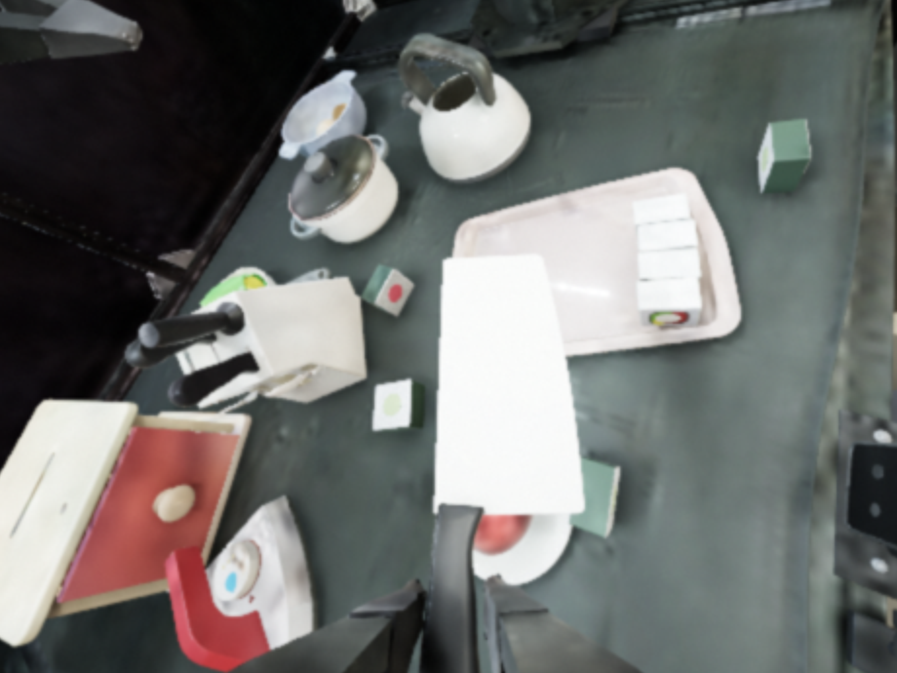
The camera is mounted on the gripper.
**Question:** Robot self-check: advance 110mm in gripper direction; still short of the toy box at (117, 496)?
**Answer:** Yes

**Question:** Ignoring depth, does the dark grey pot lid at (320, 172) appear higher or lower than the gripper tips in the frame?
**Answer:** Higher

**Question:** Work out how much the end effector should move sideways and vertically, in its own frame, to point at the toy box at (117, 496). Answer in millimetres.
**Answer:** Left by 271mm, down by 45mm

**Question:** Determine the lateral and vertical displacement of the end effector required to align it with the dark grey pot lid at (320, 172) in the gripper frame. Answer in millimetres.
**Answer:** Left by 168mm, up by 245mm

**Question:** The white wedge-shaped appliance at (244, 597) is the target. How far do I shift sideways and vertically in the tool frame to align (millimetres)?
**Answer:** Left by 176mm, down by 122mm

